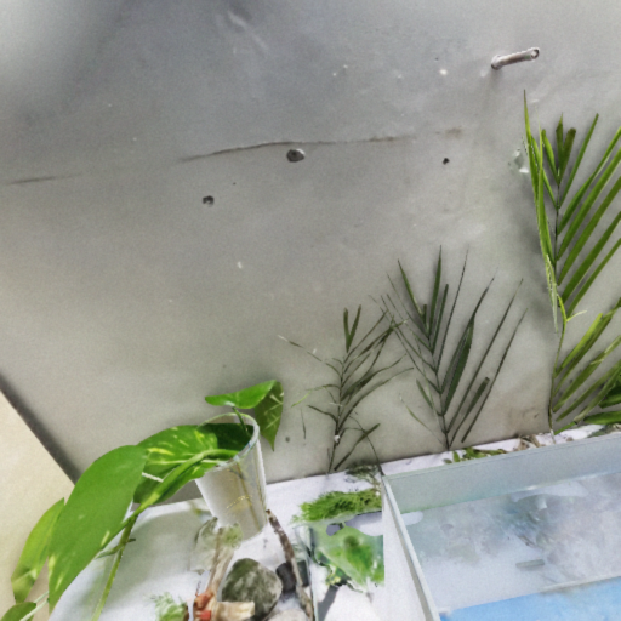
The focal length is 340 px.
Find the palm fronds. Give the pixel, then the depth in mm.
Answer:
(565, 151), 386 mm

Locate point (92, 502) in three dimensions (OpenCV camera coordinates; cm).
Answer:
(-21.8, 19.2, 33.5)

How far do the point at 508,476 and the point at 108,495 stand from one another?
1.247 ft

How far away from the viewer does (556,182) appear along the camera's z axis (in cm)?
39.8

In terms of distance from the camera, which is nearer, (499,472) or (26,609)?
(499,472)

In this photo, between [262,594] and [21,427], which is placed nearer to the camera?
[262,594]

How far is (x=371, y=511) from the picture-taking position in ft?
1.51

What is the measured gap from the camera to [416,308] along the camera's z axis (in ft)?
1.44

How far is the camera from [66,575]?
0.28 metres

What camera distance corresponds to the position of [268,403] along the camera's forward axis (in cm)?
46.1

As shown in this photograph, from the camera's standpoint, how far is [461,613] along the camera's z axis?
358 mm

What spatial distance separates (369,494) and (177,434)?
0.29 meters

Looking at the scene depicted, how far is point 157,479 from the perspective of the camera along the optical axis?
376mm

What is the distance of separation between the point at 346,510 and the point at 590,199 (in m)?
0.51

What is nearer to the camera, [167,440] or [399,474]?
[399,474]

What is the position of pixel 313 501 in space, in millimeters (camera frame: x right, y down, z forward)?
(5, 287, 503)

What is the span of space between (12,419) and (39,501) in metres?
0.11

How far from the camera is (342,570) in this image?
0.40 metres
